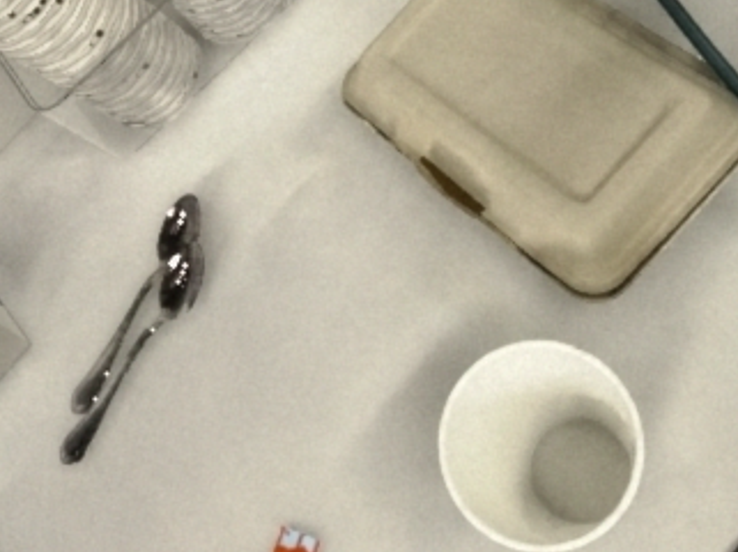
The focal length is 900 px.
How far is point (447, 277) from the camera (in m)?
0.564
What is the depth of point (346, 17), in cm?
67.9
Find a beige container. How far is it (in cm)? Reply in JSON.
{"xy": [523, 113], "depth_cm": 50.6}
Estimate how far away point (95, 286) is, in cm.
66.8
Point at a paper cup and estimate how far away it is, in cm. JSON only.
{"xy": [523, 410], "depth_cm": 46.7}
